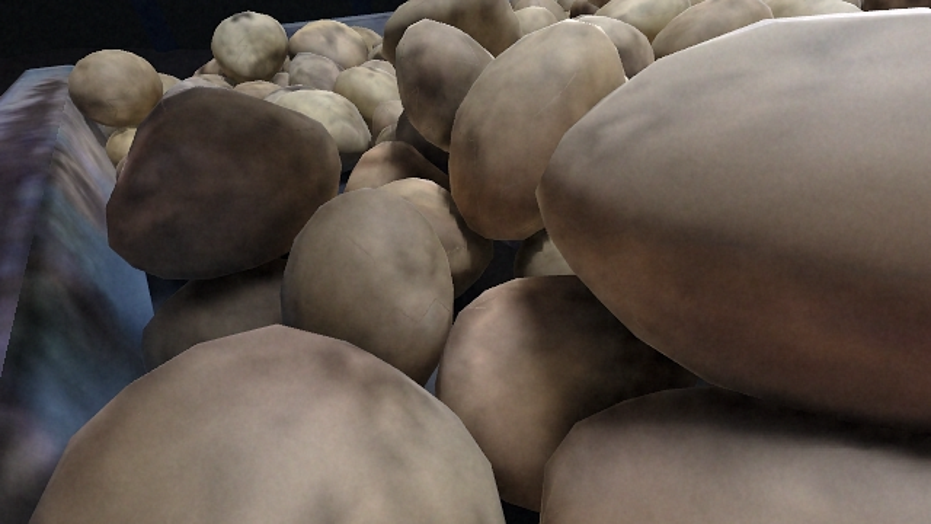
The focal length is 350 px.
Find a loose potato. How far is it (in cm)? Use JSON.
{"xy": [176, 179], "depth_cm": 6.7}
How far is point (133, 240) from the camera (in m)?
0.067
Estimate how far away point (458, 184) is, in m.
0.100
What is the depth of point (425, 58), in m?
0.109
